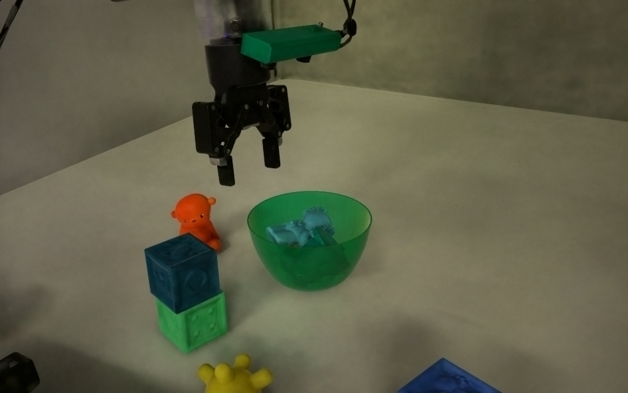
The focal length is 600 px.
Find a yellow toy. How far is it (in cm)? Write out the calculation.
Position in the image: (218, 384)
Edge pixels: (197, 373), (272, 373)
Size in the image = 272 - 197 = 75 px
Actual size ≈ 6.9 cm
Depth = focal length · actual size / size in the image = 600 · 6.9 / 75 = 55.2 cm
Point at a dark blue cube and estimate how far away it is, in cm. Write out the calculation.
Position in the image: (182, 275)
Edge pixels: (170, 238), (196, 305)
Size in the image = √((196 - 170)² + (305 - 238)²) = 72 px
Actual size ≈ 7.5 cm
Depth = focal length · actual size / size in the image = 600 · 7.5 / 72 = 62.5 cm
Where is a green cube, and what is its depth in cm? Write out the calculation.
Position in the image: (203, 331)
Edge pixels: (159, 326), (226, 318)
Size in the image = √((226 - 159)² + (326 - 318)²) = 67 px
Actual size ≈ 7.6 cm
Depth = focal length · actual size / size in the image = 600 · 7.6 / 67 = 68.1 cm
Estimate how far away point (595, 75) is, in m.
1.308
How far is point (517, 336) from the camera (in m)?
0.650
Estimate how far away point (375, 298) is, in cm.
71.6
